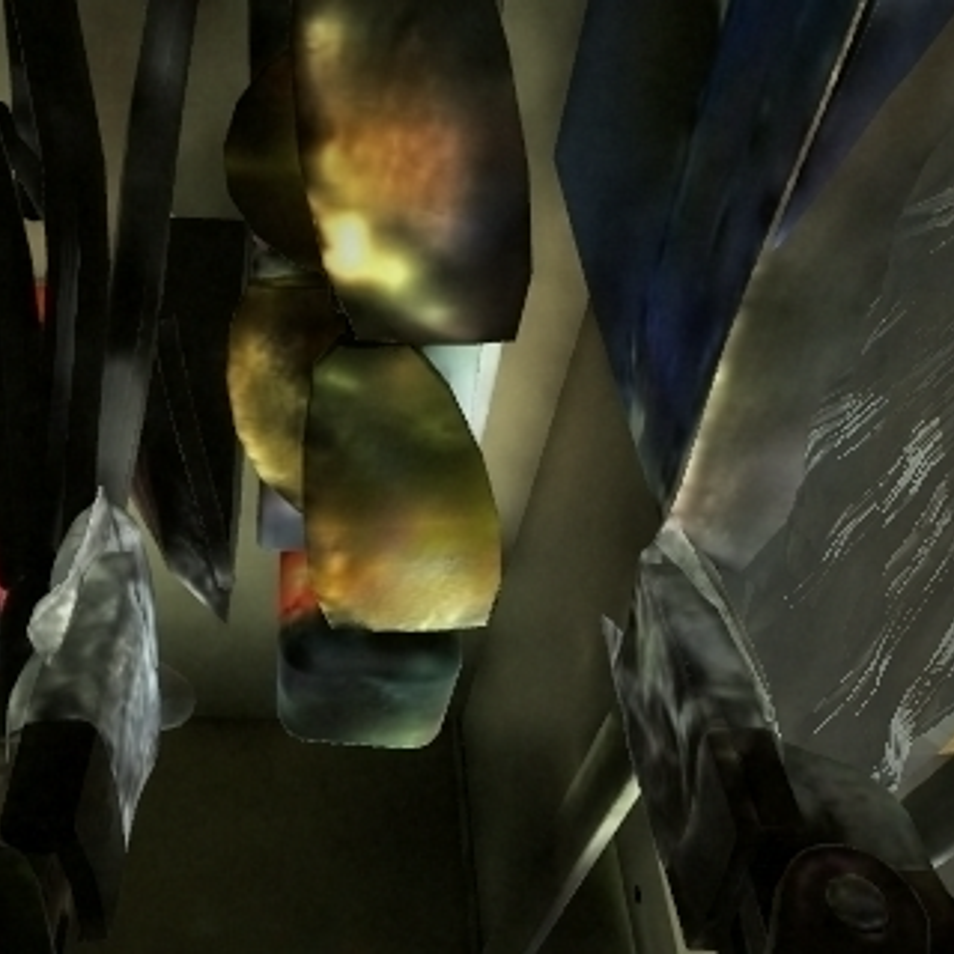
Report the distance the spot at pixel (445, 34) lies ahead of the fingertips along the gripper's heading. Measure in centimeters. Number only. -> 10.1
How far is the spot at pixel (350, 636) from the end effector fingertips, in centimeters? Number only. -> 21.2
Tell me how much farther the gripper must advance to line up with the spot at pixel (722, 278). Measure in centimeters. Number only. -> 8.9
Quick one: is the spot at pixel (722, 278) leftward of the tool tip? -> No
